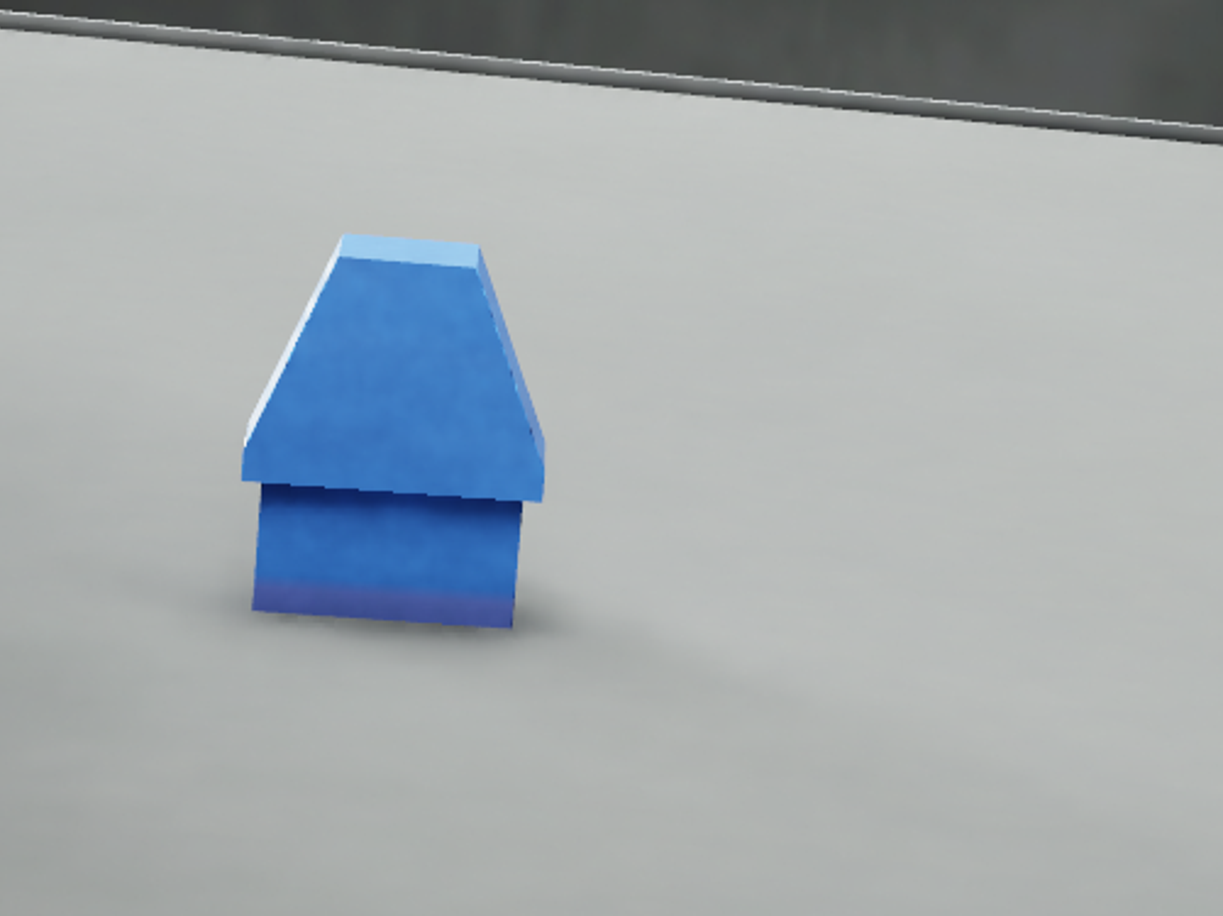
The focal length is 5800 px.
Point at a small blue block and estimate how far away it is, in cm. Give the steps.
Position in the image: (347, 462)
Opposite edges: (383, 620), (409, 239)
Size in the image = √((409 - 383)² + (620 - 239)²) = 382 px
Physical size ≈ 2.7 cm
Distance = focal length × physical size / size in the image = 5800 × 2.7 / 382 = 41.0 cm
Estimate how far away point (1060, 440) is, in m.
0.496
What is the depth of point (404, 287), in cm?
40.7
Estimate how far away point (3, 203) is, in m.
0.555
